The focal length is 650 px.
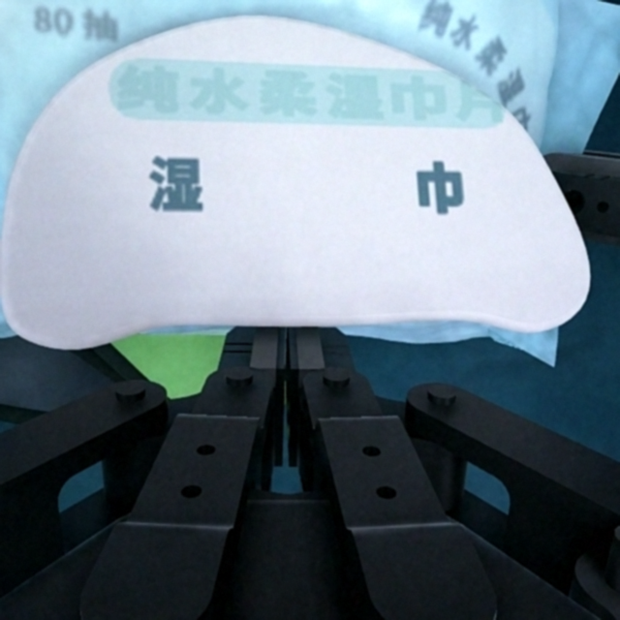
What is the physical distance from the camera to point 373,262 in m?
0.137

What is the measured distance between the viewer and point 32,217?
12.8 centimetres

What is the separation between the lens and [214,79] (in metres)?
0.139

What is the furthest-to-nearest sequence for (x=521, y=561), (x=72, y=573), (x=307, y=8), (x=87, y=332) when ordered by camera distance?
(x=307, y=8), (x=87, y=332), (x=521, y=561), (x=72, y=573)

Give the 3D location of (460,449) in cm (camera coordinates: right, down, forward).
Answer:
(2.4, 2.2, 10.3)

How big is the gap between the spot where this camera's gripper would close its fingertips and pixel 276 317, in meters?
0.026

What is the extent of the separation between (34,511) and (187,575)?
4.0cm

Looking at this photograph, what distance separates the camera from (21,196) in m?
0.128

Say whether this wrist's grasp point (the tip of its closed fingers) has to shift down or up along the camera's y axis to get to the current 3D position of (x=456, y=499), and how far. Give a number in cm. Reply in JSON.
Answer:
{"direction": "down", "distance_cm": 2.2}

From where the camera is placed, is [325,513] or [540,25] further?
[540,25]

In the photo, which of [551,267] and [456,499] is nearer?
[456,499]

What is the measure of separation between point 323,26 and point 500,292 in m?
0.071

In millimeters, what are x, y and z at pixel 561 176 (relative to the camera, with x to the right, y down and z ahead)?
(67, -35, 172)

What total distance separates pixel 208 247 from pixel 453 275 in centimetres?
5.2

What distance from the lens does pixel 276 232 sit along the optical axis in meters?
0.135

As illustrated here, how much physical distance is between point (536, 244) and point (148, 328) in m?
0.085

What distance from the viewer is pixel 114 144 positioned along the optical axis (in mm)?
133

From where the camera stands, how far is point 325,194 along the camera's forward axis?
138mm

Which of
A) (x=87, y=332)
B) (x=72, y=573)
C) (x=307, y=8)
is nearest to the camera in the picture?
(x=72, y=573)

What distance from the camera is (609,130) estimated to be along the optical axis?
0.237 metres

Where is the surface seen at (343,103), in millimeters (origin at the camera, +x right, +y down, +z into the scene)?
(7, -46, 142)

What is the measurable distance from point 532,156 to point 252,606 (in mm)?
117

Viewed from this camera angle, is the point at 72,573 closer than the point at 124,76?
Yes

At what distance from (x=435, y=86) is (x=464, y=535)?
0.356ft

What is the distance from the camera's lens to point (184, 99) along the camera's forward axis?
137 millimetres

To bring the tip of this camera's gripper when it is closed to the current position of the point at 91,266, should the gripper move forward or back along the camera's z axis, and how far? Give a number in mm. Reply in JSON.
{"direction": "back", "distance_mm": 28}

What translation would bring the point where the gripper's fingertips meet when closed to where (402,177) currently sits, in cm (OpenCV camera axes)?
(2.6, -4.0, -1.4)
